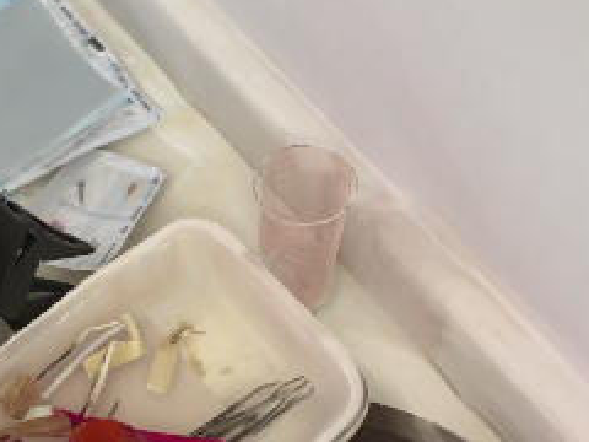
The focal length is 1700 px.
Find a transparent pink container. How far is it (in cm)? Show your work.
Pixel: (305, 271)
Edges: (258, 212), (340, 234)
Apparent size = √((340 - 258)² + (234 - 212)²) = 85 px
True size ≈ 6.5 cm
Depth = focal length × true size / apparent size = 1700 × 6.5 / 85 = 130.0 cm
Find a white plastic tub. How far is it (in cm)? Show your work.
Pixel: (177, 261)
Edges: (146, 238), (146, 429)
Apparent size = 429 - 238 = 191 px
True size ≈ 14.7 cm
Depth = focal length × true size / apparent size = 1700 × 14.7 / 191 = 130.8 cm
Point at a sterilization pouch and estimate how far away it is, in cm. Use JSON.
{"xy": [45, 72], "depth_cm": 151.3}
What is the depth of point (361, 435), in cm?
133.8
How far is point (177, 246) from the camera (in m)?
1.37
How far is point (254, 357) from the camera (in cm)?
135.1
